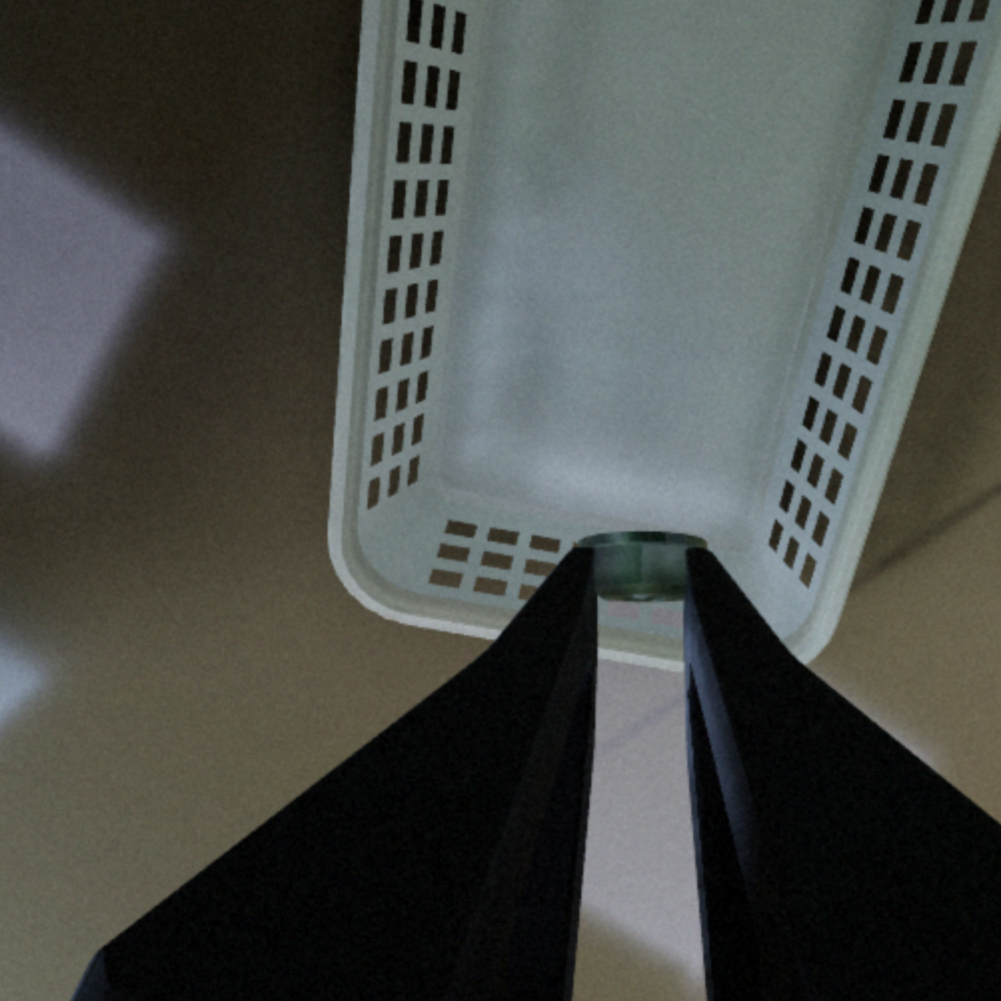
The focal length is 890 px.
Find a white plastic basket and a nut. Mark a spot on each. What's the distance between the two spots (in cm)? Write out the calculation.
White plastic basket: pixel (628, 218), depth ~ 23.7 cm
Nut: pixel (636, 564), depth ~ 11.0 cm
Difference in the image plane ~ 8.1 cm
Depth difference = 23.7 - 11.0 = 12.7 cm
Distance = sqrt(difference in the image plane**2 + depth difference**2) = sqrt(8.1**2 + 12.7**2) = 15.1 cm
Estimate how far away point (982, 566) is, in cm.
27.4
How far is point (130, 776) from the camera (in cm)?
31.8
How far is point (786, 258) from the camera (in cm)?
23.9
